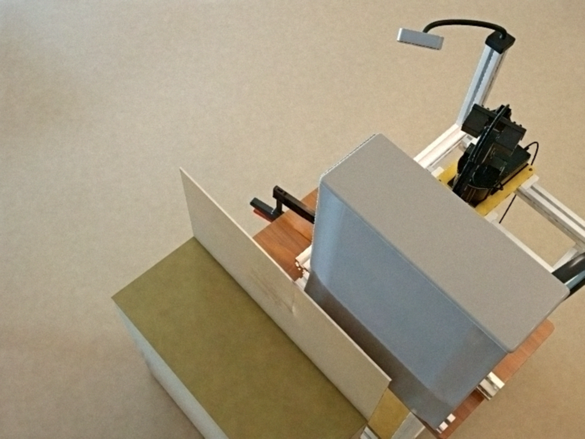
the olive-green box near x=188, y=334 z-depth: 157 centimeters
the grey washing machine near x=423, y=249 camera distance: 98 centimeters
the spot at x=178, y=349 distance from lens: 155 centimeters
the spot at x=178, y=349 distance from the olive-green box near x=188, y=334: 4 centimeters
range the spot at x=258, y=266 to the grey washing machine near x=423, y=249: 52 centimeters
